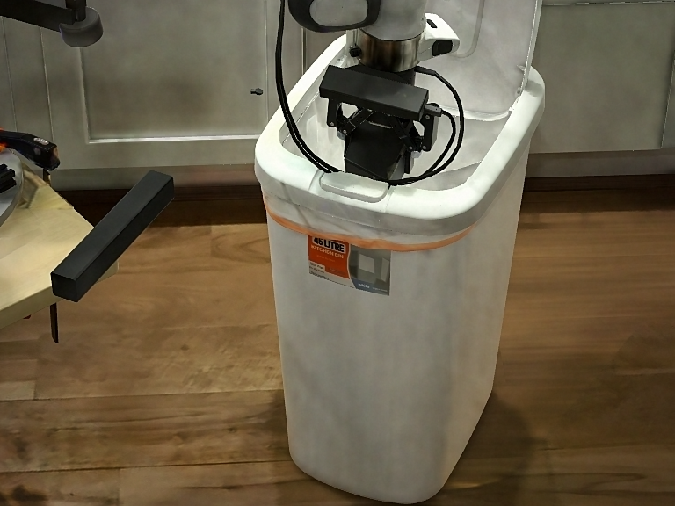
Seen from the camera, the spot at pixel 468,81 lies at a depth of 2.45 m.
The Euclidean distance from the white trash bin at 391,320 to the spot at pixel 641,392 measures 0.61 m.
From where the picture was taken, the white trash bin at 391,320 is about 2.36 m away.
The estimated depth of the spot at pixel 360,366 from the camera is 2.44 m.
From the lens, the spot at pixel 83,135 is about 2.96 m away.
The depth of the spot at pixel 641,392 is 2.80 m.
